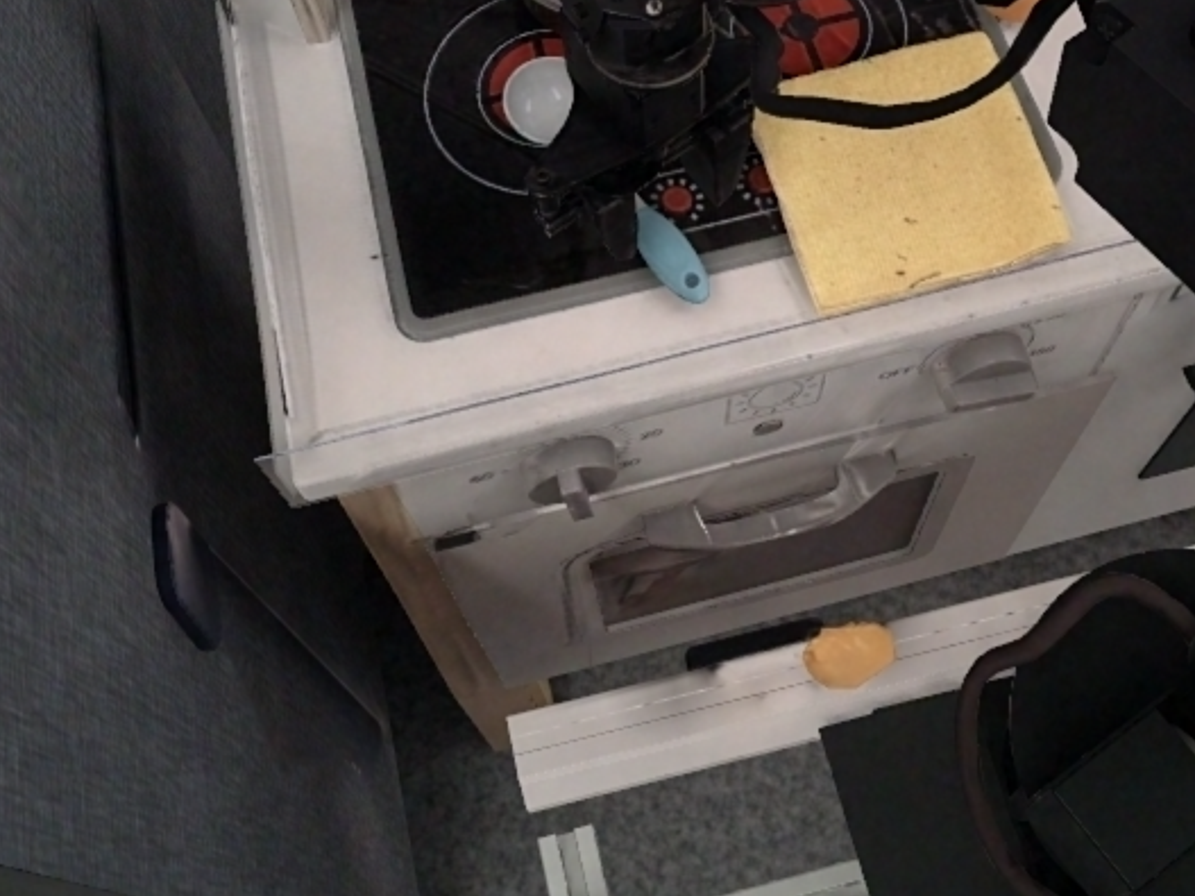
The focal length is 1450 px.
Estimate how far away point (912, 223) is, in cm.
57.7
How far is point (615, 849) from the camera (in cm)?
108.4
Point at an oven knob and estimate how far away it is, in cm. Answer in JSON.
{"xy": [978, 377], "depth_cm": 61.4}
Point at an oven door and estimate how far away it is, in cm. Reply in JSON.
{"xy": [749, 525], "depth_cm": 68.8}
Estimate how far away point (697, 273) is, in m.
0.572
